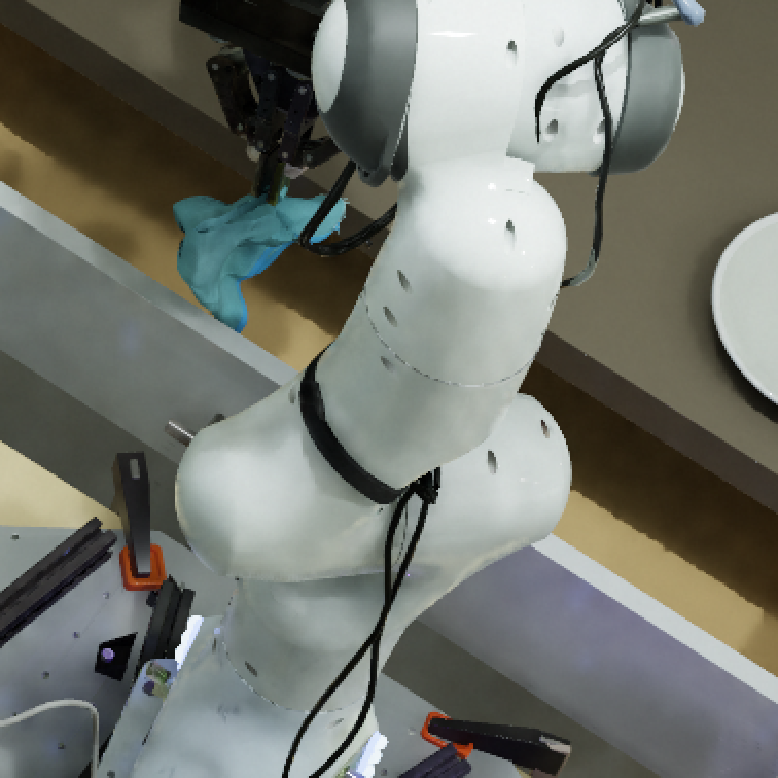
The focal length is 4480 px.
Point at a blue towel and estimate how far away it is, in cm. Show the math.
Pixel: (210, 252)
Endpoints: (181, 201), (273, 259)
Size in the image = √((273 - 181)² + (259 - 201)²) = 109 px
Real size ≈ 8.0 cm
Depth = focal length × real size / size in the image = 4480 × 8.0 / 109 = 328.8 cm
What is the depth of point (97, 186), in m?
3.480
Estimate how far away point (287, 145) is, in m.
3.161
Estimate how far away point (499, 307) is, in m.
2.579
